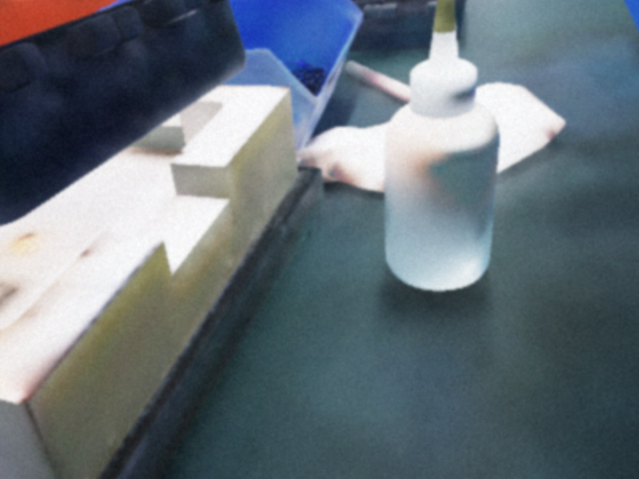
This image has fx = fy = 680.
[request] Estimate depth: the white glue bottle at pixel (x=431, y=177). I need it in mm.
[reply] 226 mm.
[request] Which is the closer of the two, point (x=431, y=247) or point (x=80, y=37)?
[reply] Point (x=80, y=37).
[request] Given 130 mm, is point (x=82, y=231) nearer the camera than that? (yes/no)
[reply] No.
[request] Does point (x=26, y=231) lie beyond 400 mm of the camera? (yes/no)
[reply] No.
